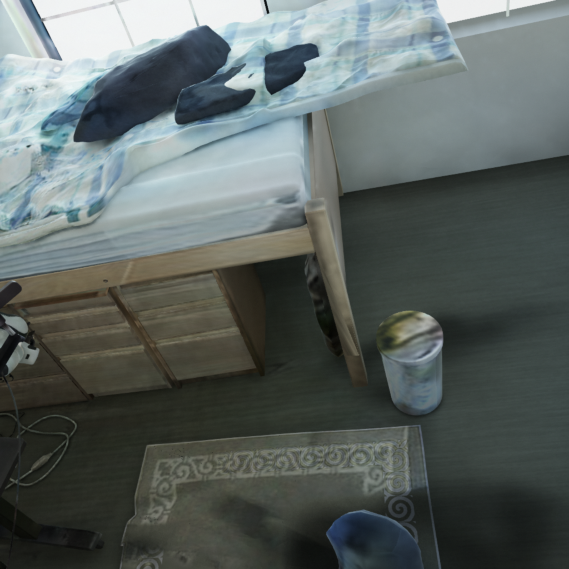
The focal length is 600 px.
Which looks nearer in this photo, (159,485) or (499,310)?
(159,485)

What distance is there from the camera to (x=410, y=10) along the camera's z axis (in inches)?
96.47

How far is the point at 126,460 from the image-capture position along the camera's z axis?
2578 millimetres

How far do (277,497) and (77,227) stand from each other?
1.23 metres

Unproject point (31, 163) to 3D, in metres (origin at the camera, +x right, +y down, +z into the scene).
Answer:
(-0.918, -0.441, 2.196)

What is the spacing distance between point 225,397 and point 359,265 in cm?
95.6

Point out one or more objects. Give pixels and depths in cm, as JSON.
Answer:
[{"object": "round bin", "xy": [422, 345], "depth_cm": 216.0}]

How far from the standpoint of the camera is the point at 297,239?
76.53 inches

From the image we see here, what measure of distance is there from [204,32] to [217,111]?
0.53 meters

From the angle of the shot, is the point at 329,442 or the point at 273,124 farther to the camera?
the point at 329,442

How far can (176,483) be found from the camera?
7.994ft

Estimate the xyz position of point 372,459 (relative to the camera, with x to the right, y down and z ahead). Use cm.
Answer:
(33.5, 67.0, 231.5)

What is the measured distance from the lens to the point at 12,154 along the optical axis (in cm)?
216.9

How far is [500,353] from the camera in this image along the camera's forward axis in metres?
2.52

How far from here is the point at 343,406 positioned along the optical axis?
251.7cm

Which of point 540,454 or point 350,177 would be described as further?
point 350,177

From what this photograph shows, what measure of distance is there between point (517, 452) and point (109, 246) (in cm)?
162.4

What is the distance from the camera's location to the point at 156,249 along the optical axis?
199.4 cm
